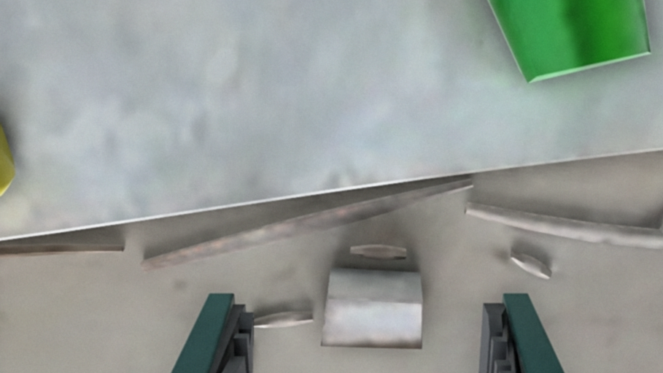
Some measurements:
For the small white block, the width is 17 millimeters.
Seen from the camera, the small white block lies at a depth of 133 millimeters.
